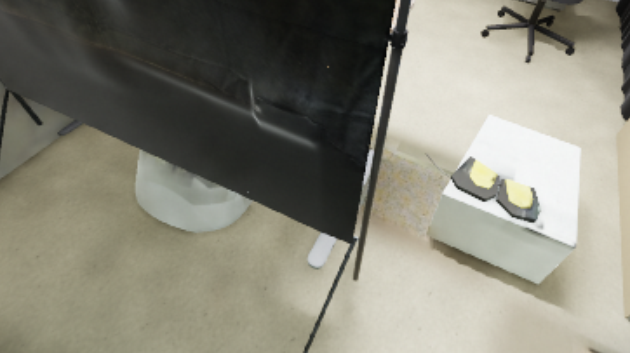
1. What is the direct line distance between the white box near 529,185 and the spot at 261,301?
Around 1.11m.
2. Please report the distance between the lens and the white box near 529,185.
I'd estimate 1.46m.
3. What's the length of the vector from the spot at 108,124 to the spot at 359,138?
Around 1.04m.
